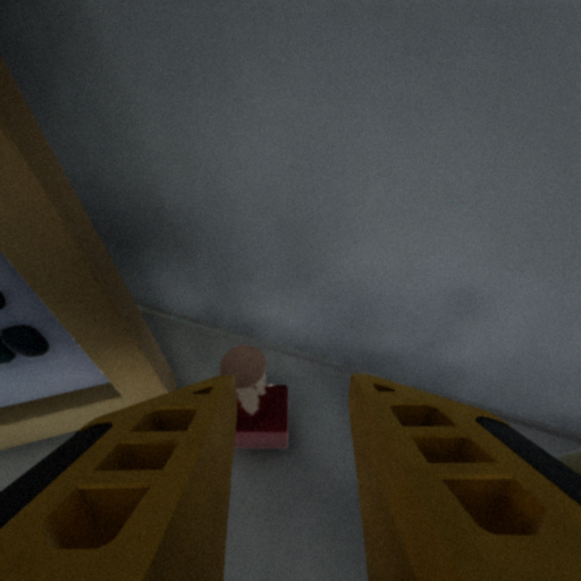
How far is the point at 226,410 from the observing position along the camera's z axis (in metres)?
0.076

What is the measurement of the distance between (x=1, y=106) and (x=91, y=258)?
45 mm

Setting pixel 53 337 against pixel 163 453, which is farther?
pixel 53 337

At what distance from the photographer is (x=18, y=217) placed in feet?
0.275

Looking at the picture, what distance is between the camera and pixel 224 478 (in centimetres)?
7.1

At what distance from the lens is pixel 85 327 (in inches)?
4.51

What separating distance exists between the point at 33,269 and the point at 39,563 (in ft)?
0.297

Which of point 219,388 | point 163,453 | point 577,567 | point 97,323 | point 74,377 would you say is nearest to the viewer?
point 577,567

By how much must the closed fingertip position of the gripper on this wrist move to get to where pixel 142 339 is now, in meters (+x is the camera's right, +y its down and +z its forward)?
(-0.067, -0.006, 0.043)

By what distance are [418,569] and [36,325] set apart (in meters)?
0.144

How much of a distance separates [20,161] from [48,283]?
0.131ft

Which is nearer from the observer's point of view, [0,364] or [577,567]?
[577,567]

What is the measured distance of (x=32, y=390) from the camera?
141 mm

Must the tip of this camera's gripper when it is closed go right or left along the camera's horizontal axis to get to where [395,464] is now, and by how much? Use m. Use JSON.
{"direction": "right", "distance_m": 0.016}

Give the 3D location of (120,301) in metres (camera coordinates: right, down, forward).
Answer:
(-0.068, 0.004, 0.119)

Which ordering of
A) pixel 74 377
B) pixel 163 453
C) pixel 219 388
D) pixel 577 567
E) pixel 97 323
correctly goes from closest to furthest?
pixel 577 567 → pixel 163 453 → pixel 219 388 → pixel 97 323 → pixel 74 377

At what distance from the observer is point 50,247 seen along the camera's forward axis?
92 mm

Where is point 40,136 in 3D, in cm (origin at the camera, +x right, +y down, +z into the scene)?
(-7.2, -4.4, 8.6)

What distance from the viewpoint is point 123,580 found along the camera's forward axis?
0.030 metres

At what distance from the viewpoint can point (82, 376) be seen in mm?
144

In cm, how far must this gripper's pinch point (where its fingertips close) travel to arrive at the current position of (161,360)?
9.5

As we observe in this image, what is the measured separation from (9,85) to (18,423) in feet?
0.470

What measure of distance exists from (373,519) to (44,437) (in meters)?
0.171

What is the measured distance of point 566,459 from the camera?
0.086 meters

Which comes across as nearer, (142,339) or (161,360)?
(142,339)

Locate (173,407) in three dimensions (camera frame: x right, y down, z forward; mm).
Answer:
(-26, 26, 67)

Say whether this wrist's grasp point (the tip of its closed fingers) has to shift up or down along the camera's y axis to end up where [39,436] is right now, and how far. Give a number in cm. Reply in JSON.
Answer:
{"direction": "down", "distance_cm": 4.5}
